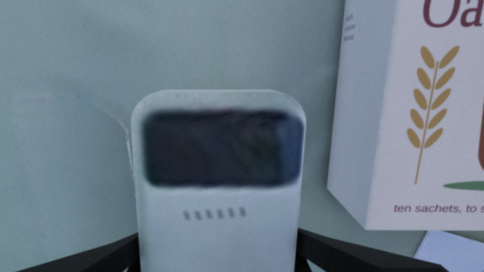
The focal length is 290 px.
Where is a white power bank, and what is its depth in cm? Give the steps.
Location: (215, 198)
Endpoints: (135, 193), (299, 207)
Apparent size = sqrt((299 - 135)^2 + (207 - 193)^2) = 165 px
Physical size ≈ 6.8 cm
Depth = focal length * physical size / apparent size = 290 * 6.8 / 165 = 12.0 cm
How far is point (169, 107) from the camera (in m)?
0.109
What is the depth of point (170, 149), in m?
0.114
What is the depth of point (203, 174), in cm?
11.6
